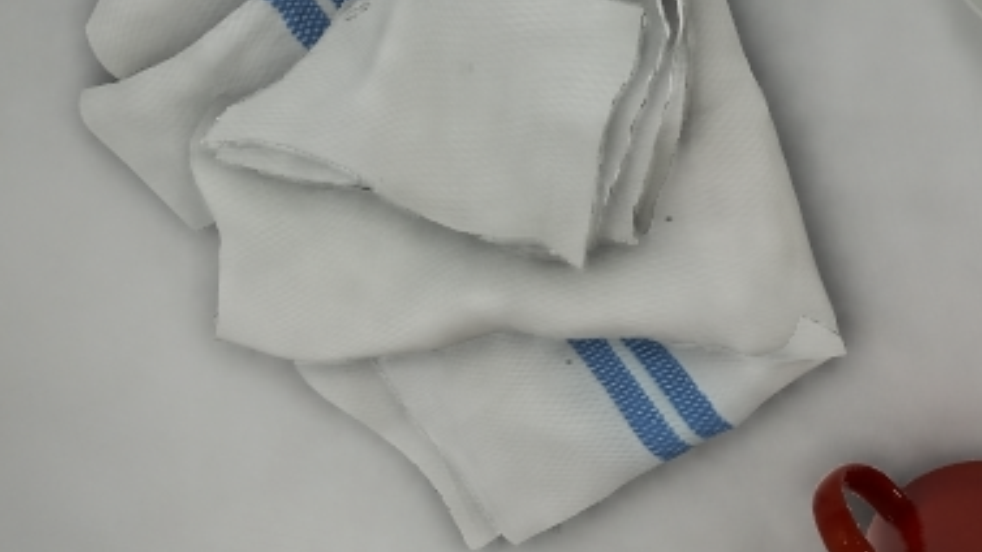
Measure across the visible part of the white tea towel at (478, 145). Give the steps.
Actual size ≈ 17.3 cm
Opposite edges: (219, 289), (729, 7)
Size in the image = √((729 - 219)² + (289 - 7)²) = 583 px
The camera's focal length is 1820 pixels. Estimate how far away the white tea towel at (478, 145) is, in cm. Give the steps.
Depth = focal length × actual size / size in the image = 1820 × 17.3 / 583 = 54.0 cm
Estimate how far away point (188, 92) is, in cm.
53.2
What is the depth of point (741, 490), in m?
0.588
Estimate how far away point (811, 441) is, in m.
0.577
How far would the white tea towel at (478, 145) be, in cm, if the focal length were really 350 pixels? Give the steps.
Depth = focal length × actual size / size in the image = 350 × 17.3 / 583 = 10.4 cm
